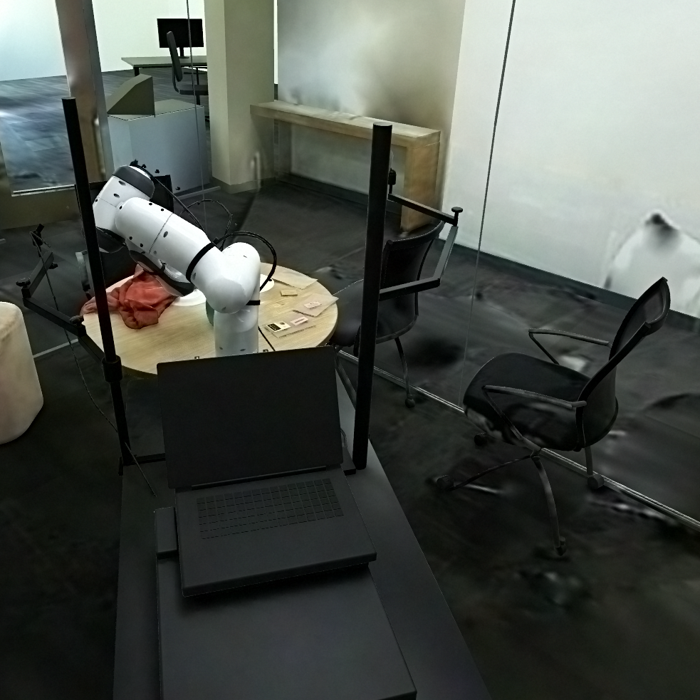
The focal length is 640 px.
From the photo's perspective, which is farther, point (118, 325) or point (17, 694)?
point (118, 325)

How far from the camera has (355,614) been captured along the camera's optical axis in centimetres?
109.1

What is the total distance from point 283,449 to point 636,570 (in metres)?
1.643

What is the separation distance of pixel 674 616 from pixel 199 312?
6.281 feet

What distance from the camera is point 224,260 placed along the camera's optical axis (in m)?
1.442

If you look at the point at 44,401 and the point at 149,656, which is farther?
the point at 44,401

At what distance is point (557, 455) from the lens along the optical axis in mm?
2809

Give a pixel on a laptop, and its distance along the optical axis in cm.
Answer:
(270, 473), 129.7 cm

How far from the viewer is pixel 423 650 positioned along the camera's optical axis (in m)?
1.141

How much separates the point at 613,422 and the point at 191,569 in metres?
1.731

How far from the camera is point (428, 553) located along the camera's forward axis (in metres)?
2.335

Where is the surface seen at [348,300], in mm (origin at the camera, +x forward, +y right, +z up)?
(3022, -8, 237)

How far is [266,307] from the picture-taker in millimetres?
2365

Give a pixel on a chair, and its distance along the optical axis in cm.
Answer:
(560,419), 231.5 cm

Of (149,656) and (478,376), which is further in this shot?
(478,376)

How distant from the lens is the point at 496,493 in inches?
103.10

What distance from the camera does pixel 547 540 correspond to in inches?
95.34

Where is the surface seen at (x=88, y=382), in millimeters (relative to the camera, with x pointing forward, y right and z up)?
(3149, -1303, -160)

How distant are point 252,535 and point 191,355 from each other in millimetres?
1003
